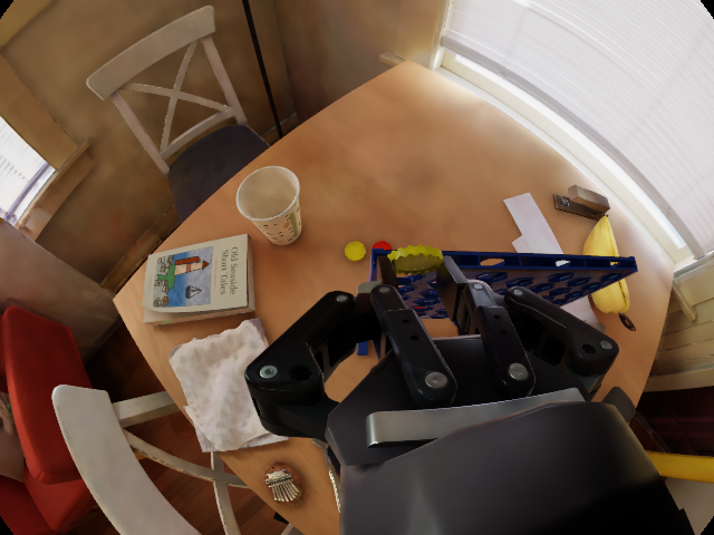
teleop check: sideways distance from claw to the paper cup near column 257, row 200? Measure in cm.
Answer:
18.1 cm left.
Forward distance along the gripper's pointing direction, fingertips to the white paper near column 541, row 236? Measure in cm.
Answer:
29.7 cm.
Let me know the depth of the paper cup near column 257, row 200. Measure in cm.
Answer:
42.8 cm.
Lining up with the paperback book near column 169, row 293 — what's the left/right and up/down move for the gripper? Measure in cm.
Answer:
32.5 cm left, 13.2 cm down.
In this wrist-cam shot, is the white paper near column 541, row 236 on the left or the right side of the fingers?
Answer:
Right.
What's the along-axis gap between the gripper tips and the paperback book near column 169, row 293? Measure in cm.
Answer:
19.7 cm.
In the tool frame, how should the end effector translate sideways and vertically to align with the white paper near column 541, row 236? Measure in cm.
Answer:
30.7 cm right, 7.3 cm down.
